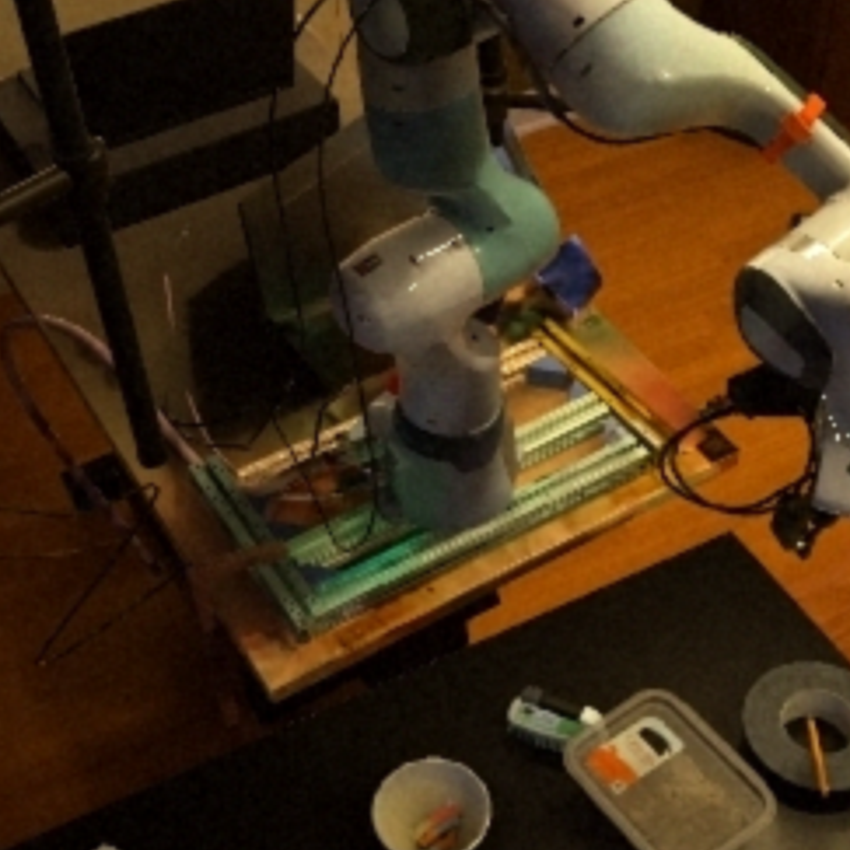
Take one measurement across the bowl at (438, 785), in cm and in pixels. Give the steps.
Real size ≈ 11.6 cm
Edge pixels: (371, 816), (489, 816)
Apparent size = 489 - 371 = 118 px
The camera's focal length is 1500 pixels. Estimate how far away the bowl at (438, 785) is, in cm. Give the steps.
Distance = focal length × real size / apparent size = 1500 × 11.6 / 118 = 147.5 cm
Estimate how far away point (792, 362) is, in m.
1.144
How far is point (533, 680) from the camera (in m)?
1.637
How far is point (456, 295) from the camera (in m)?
1.447
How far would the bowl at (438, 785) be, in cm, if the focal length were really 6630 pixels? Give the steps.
Distance = focal length × real size / apparent size = 6630 × 11.6 / 118 = 651.8 cm
